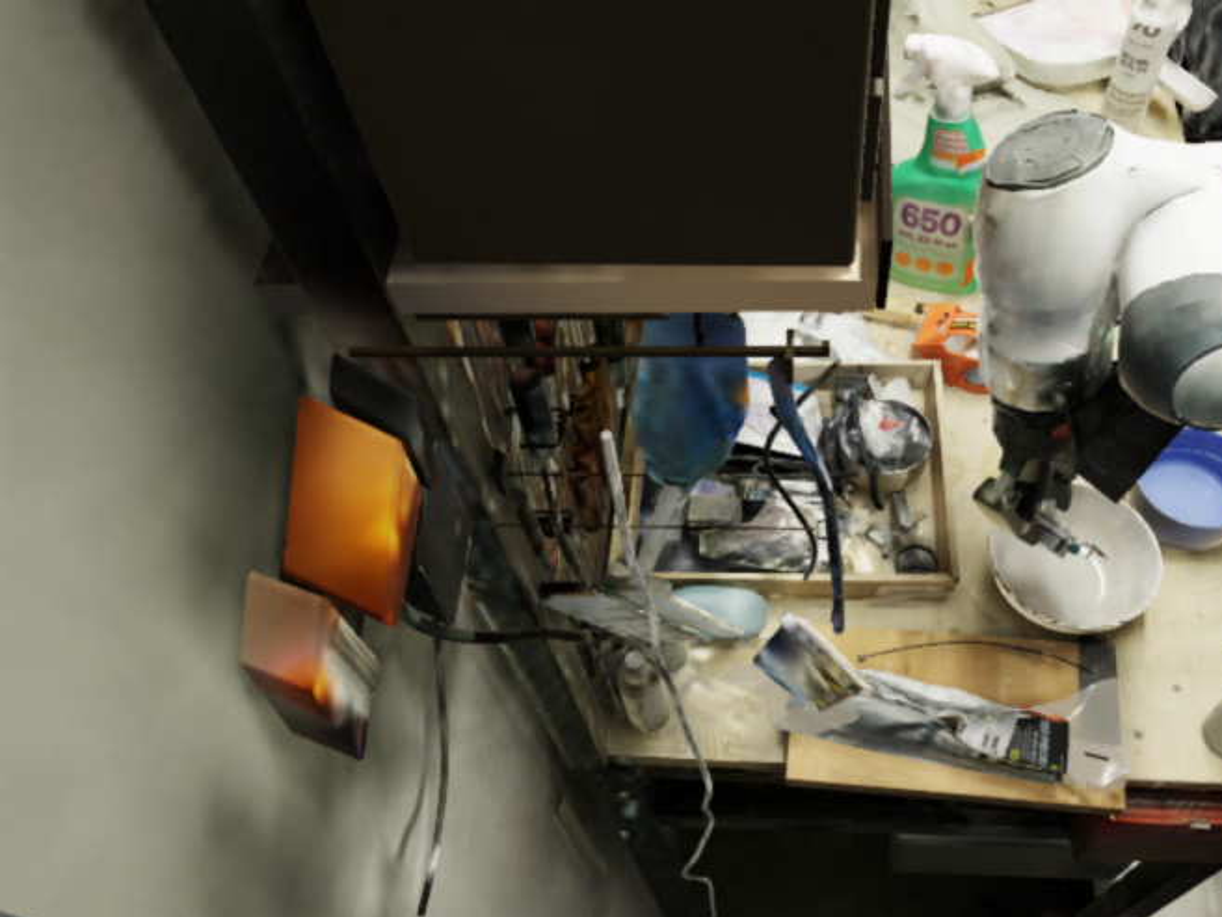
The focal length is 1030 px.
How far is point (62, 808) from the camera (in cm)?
28.7
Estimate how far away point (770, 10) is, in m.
0.29
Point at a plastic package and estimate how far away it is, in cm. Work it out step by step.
Pixel: (1007, 731)
Endpoints: (766, 723), (1125, 736)
Span in pixels = sqrt((1125 - 766)^2 + (736 - 723)^2) = 359 px
Real span: about 27.7 cm
Depth = focal length * real span / span in pixels = 1030 * 27.7 / 359 = 79.5 cm
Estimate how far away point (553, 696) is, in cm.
71.3
